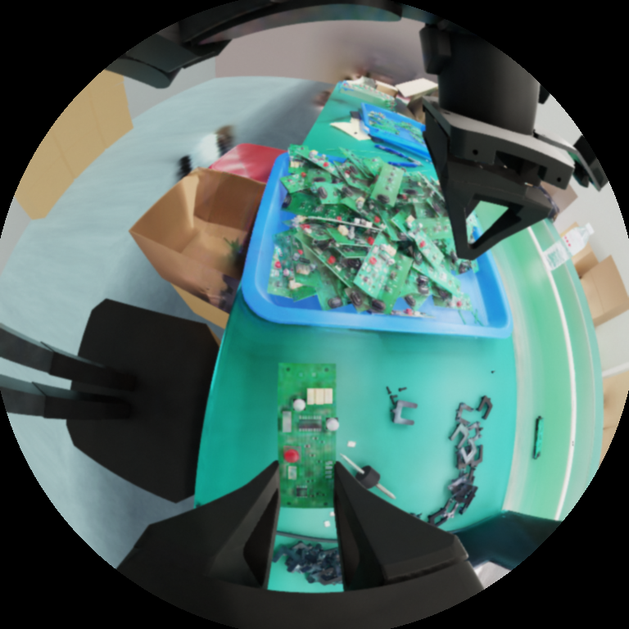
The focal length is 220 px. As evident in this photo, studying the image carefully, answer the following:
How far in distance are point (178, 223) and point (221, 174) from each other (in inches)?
8.09

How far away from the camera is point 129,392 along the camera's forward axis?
0.511 meters

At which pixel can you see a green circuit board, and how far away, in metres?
(300,469), 0.085 metres

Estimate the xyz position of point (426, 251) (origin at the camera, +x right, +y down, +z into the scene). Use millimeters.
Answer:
(123, -69, 217)

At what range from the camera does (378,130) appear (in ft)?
1.192

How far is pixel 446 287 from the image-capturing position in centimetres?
22.0

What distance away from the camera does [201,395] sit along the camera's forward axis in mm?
565

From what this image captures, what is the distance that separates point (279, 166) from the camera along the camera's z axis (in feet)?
0.782

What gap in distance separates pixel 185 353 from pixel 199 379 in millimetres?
94

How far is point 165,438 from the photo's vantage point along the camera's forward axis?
48.9 centimetres

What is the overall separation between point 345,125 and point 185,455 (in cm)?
99.6

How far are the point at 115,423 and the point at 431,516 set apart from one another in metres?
0.847

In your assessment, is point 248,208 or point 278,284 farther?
point 248,208

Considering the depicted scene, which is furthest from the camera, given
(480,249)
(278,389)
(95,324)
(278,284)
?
(95,324)

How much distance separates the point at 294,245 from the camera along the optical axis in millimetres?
206

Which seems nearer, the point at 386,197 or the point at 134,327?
the point at 386,197

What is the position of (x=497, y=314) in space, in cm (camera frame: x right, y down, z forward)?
(25.1, 0.1, 23.4)

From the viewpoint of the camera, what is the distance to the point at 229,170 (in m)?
0.644
